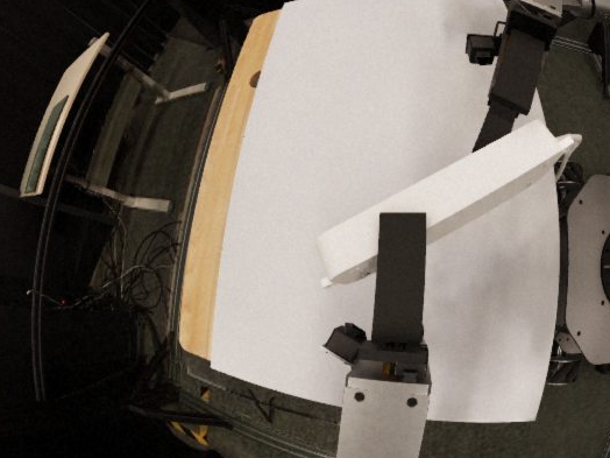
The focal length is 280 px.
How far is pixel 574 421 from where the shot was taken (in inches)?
21.39

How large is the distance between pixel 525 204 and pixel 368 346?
31.3cm

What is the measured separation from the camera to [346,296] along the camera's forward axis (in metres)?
0.363

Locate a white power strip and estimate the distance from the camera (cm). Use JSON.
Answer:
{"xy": [343, 244], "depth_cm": 18.2}

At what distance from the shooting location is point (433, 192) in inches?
6.56

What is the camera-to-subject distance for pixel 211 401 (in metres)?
1.103

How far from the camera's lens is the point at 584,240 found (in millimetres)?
472

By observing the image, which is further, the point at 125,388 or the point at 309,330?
the point at 125,388

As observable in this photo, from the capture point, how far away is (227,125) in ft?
1.743

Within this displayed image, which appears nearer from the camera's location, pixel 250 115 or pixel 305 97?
pixel 305 97

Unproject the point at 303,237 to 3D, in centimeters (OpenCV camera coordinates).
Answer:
(-0.2, 1.2, 40.2)

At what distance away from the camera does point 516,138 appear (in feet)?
0.492

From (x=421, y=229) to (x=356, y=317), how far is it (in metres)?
0.227

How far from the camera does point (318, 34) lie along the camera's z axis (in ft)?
1.568

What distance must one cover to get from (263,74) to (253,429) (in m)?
1.277

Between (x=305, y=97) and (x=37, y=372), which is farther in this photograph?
(x=37, y=372)

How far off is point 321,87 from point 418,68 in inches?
6.57

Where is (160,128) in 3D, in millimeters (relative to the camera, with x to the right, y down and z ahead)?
(-967, -657, 1641)
